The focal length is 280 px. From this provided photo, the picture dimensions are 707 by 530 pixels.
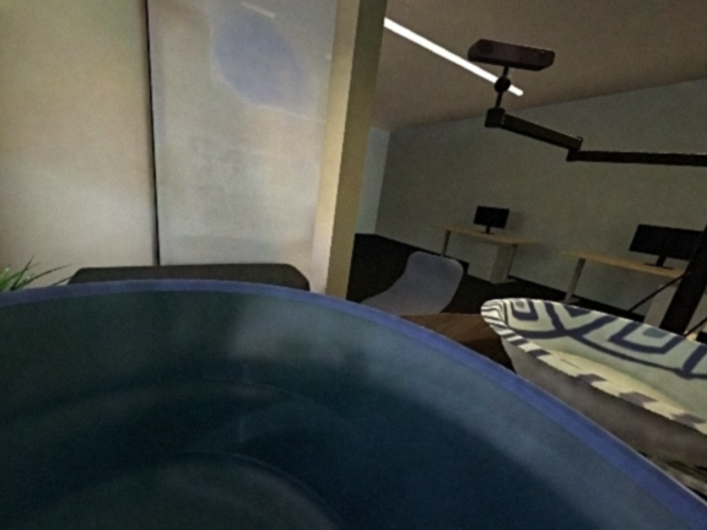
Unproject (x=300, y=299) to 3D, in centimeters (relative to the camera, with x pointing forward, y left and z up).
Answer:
(10.2, 2.1, -1.3)

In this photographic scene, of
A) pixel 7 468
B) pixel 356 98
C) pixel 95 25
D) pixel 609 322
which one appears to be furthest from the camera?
pixel 356 98

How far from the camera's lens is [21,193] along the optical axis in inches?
35.68

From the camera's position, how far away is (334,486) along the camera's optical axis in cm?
8.6

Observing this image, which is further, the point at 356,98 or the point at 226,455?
the point at 356,98

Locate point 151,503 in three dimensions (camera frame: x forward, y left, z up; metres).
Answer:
(0.081, 0.064, -0.075)

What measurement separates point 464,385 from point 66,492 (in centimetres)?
11.7

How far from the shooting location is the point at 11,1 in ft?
2.584

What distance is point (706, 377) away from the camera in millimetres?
188

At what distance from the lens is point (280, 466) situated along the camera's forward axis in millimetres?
92

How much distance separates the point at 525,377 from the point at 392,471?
0.132 meters

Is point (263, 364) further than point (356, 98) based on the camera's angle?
No

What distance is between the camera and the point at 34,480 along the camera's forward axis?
0.225 ft

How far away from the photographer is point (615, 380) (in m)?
0.207

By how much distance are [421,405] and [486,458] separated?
0.018 meters

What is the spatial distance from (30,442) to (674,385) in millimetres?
317

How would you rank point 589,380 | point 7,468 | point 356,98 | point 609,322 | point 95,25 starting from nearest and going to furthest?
point 7,468 < point 589,380 < point 609,322 < point 95,25 < point 356,98

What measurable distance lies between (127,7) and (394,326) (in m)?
1.548

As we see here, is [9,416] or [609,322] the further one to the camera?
[609,322]

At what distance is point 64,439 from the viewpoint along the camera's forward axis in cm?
7.4

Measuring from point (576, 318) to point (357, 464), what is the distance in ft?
0.749

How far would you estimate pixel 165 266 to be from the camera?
3.695 ft

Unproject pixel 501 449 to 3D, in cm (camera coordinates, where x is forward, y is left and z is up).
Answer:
(6.6, -3.3, -4.2)
